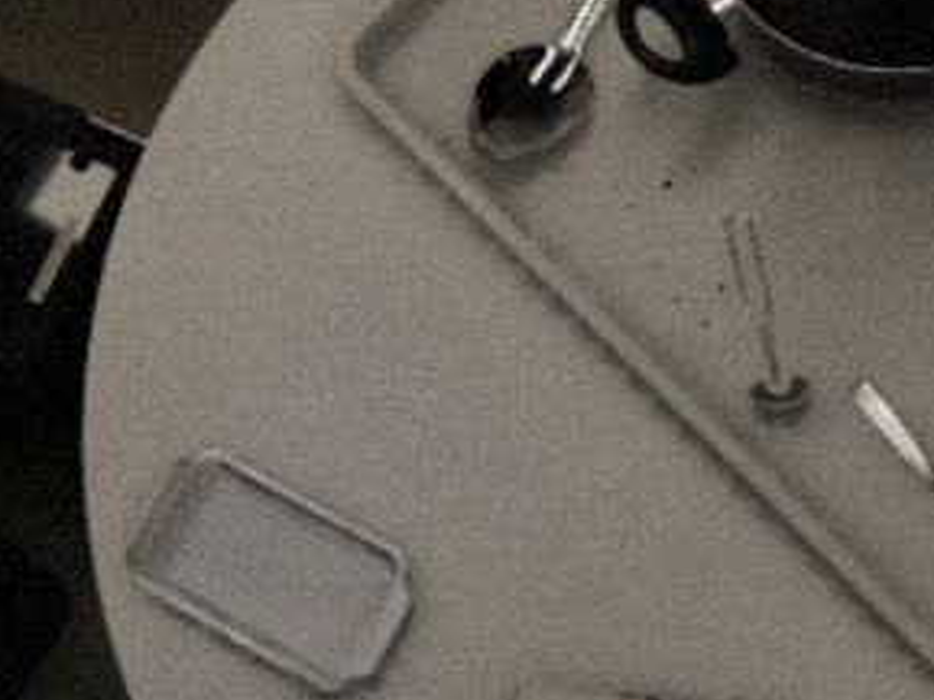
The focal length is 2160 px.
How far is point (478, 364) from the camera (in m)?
1.366
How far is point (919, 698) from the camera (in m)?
1.272
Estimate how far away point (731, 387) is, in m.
1.333
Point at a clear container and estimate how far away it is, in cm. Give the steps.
Pixel: (296, 614)
Edge pixels: (149, 506), (363, 628)
Size in pixels = sqrt((363 - 149)**2 + (628 - 506)**2) = 246 px
Real size ~ 14.9 cm
Depth = focal length * real size / size in pixels = 2160 * 14.9 / 246 = 130.8 cm
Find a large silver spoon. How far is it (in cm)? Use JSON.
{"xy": [497, 121], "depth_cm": 138.7}
